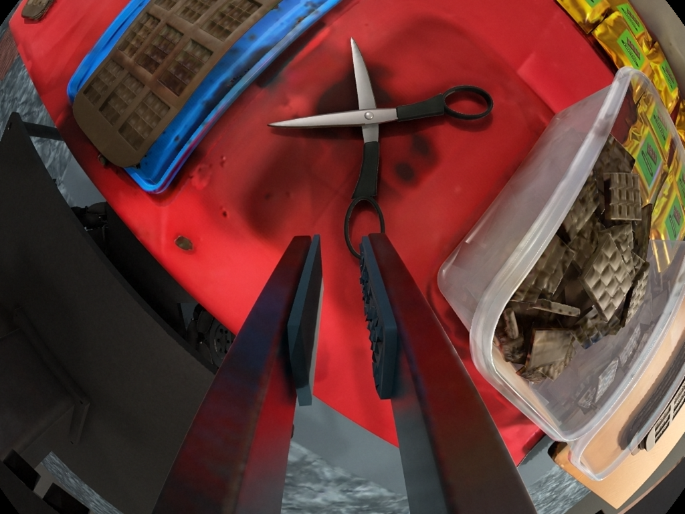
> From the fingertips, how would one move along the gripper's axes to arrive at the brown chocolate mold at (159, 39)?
13.2 cm left, 13.7 cm up and 9.2 cm forward, gripper frame.
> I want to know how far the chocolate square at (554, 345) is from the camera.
That's 13.2 cm.
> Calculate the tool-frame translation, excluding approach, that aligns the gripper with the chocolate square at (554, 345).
The alignment correction needed for the chocolate square at (554, 345) in the tool frame is 12.8 cm right and 6.0 cm down.
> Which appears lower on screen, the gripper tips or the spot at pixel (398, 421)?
The spot at pixel (398, 421) is lower in the photo.
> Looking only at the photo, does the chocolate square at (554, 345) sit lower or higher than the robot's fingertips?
The chocolate square at (554, 345) is lower in the photo.
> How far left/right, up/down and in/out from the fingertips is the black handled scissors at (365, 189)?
1.4 cm right, 1.6 cm up and 7.0 cm forward in the gripper frame.
